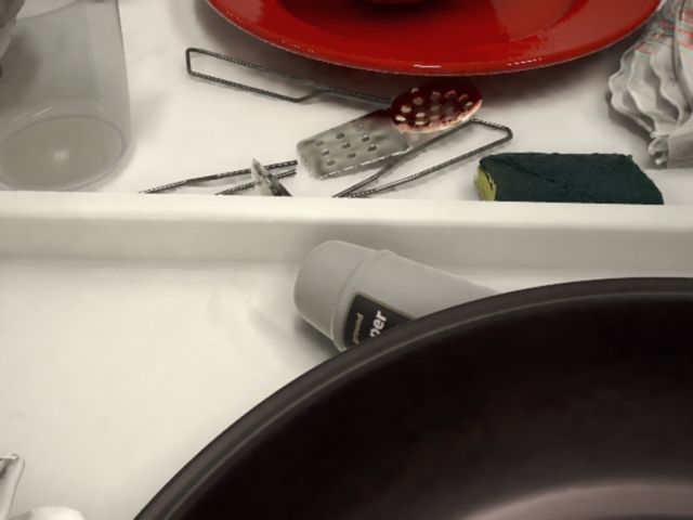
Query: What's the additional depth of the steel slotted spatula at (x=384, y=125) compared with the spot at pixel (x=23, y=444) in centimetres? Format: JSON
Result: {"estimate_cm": 11.4}
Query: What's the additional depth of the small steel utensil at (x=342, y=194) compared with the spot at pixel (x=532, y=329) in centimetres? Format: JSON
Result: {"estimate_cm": 12.0}
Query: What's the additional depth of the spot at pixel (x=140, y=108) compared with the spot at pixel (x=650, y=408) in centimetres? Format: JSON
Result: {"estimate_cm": 15.6}
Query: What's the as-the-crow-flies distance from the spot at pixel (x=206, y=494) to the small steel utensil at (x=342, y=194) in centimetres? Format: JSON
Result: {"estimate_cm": 18.1}
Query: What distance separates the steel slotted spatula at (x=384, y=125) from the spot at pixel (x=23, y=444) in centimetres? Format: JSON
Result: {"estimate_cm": 20.1}
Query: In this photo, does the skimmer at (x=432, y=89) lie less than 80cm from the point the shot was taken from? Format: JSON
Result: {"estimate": true}
